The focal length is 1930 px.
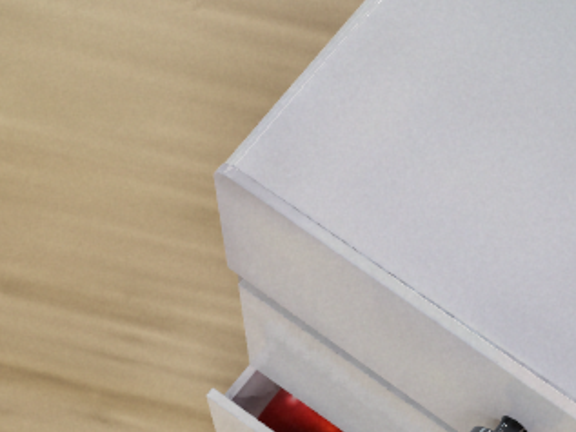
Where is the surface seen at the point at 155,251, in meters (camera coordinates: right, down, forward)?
(-0.040, 0.011, 0.579)

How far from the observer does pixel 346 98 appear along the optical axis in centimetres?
41.3

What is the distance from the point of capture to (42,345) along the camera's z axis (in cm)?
56.8

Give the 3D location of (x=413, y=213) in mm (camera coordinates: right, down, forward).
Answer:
(26, -1, 400)

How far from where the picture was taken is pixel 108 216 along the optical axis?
58.5 cm

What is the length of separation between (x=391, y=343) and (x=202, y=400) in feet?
0.492

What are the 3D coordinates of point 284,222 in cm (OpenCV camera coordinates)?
(-0.1, 0.1, 40.4)

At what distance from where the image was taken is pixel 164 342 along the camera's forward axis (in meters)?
0.567

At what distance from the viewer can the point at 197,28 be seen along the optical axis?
2.009ft

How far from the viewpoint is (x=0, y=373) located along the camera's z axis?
0.564 meters

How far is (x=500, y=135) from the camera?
40.7 cm

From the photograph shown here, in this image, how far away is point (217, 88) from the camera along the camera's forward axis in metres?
0.603

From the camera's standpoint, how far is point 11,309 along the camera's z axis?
57.3cm
